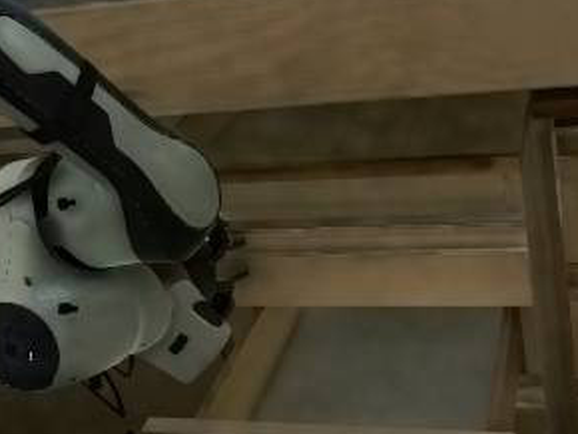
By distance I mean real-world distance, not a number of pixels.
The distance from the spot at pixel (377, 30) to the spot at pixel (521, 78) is 4.8 inches.
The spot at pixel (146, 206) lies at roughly 22.1 inches from the camera.
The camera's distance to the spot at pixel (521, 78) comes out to 23.2 inches.
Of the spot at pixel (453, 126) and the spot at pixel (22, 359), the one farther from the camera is the spot at pixel (453, 126).
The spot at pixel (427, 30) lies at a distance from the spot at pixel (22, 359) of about 15.2 inches.
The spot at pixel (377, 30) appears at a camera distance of 23.9 inches.
